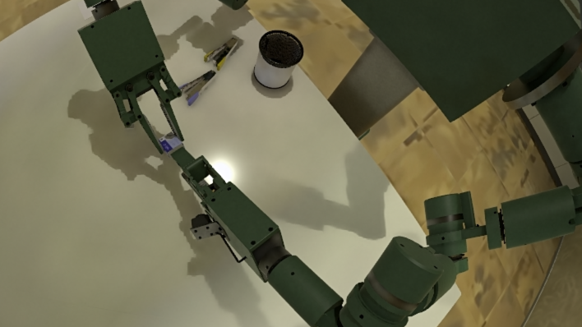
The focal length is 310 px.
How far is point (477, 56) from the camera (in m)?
0.344
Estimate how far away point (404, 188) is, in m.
1.781
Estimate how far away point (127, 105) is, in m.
0.603
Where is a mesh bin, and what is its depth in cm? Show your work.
Location: (281, 59)
Edge pixels: (262, 86), (289, 32)
Size in the image = √((289 − 262)² + (86 − 32)²) = 60 px
True size ≈ 12.9 cm
Depth = focal length × true size / size in the image = 310 × 12.9 / 60 = 66.7 cm
